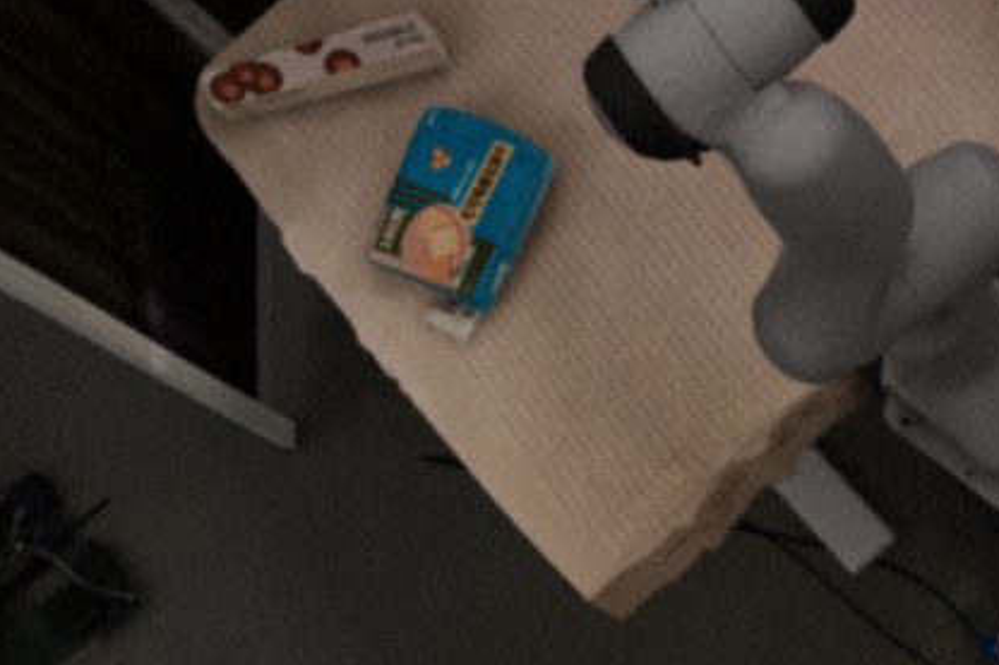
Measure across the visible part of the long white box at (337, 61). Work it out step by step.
True span ≈ 25.5 cm
Endpoints: (209, 96), (436, 36)
Span in the image = √((436 − 209)² + (96 − 36)²) = 235 px
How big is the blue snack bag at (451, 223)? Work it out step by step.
True span ≈ 17.8 cm
Endpoints: (424, 285), (496, 124)
Span in the image = √((496 − 424)² + (285 − 124)²) = 176 px
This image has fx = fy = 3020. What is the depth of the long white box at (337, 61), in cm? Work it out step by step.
Distance from the camera = focal length × true span / span in the image = 3020 × 25.5 / 235 = 327.7 cm
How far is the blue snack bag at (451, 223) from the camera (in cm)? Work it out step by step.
Distance from the camera = focal length × true span / span in the image = 3020 × 17.8 / 176 = 305.4 cm
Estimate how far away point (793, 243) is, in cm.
236.9
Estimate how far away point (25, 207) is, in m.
3.269
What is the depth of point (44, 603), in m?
3.931
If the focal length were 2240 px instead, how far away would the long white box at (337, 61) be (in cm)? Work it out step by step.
Distance from the camera = focal length × true span / span in the image = 2240 × 25.5 / 235 = 243.1 cm
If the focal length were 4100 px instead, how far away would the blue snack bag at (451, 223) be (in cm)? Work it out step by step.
Distance from the camera = focal length × true span / span in the image = 4100 × 17.8 / 176 = 414.7 cm
